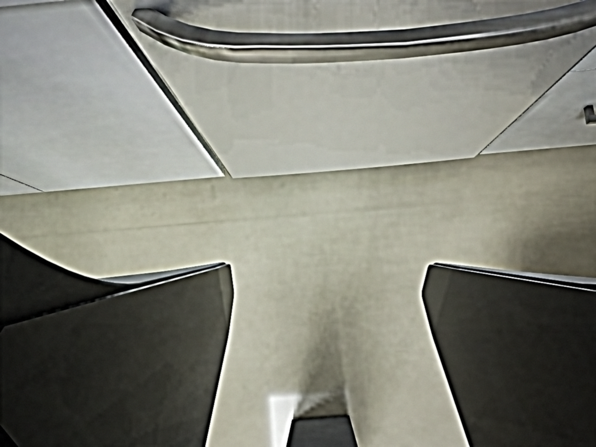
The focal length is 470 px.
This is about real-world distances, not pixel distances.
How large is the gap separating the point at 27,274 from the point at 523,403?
7.2cm

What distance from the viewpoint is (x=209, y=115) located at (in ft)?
2.50

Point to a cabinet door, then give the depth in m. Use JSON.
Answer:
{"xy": [9, 189], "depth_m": 1.137}

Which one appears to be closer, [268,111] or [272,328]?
[268,111]

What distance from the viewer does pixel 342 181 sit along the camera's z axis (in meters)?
1.25

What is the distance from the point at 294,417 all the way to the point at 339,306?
0.953ft

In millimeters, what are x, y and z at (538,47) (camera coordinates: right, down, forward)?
(319, -233, 625)

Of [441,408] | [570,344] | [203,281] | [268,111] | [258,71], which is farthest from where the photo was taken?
[441,408]

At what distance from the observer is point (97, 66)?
2.015 feet

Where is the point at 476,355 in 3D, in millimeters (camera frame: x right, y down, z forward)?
(34, 26, 91)

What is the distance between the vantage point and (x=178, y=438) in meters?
0.08

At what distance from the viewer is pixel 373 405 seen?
3.779 ft

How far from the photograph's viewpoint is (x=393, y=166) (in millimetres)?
1248

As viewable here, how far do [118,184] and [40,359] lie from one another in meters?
1.21

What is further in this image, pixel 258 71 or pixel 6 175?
pixel 6 175

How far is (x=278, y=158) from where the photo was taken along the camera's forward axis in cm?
100.6

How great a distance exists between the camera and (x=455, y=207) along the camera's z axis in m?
1.22

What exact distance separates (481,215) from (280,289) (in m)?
0.55
